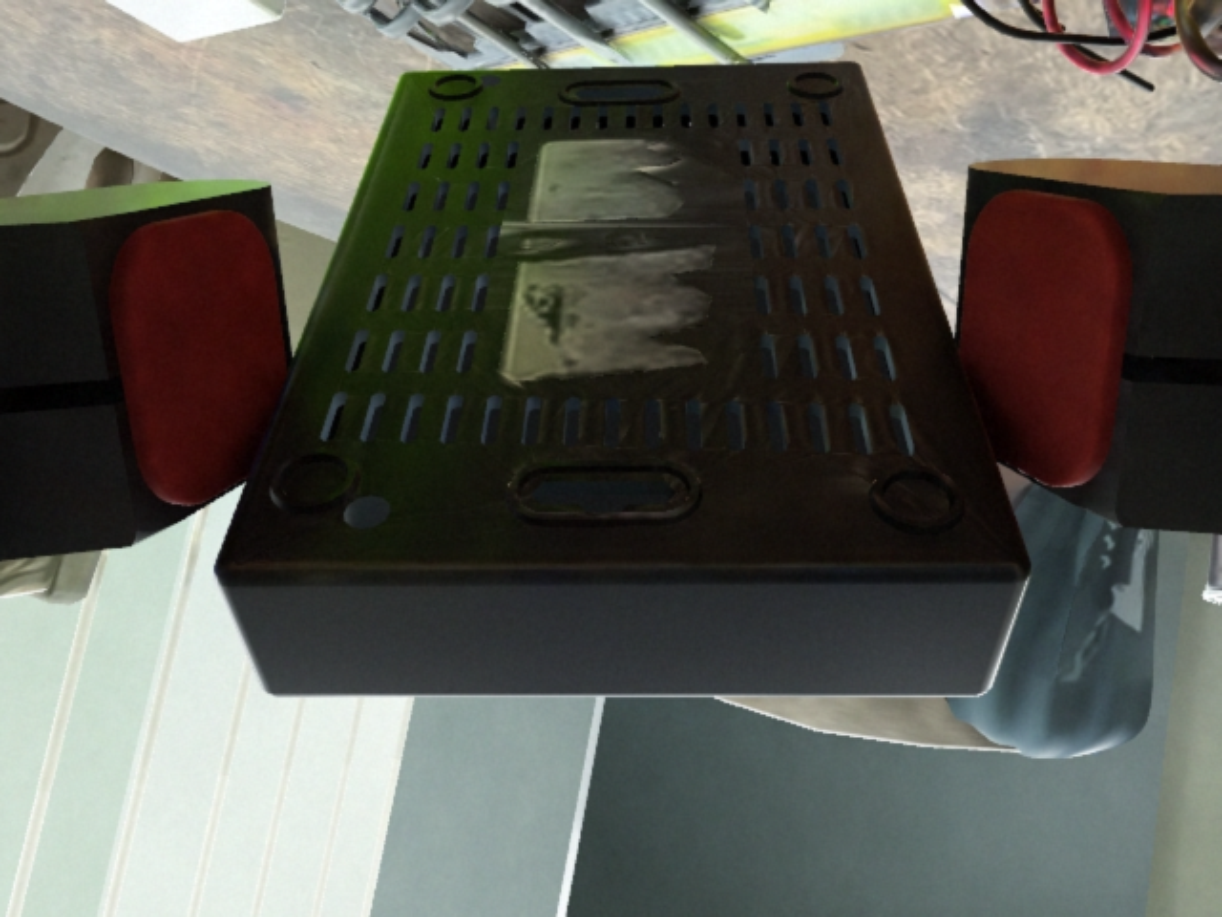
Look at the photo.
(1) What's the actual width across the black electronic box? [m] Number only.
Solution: 0.093
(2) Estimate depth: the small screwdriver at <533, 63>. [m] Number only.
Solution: 0.369
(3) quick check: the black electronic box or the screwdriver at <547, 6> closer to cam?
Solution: black electronic box
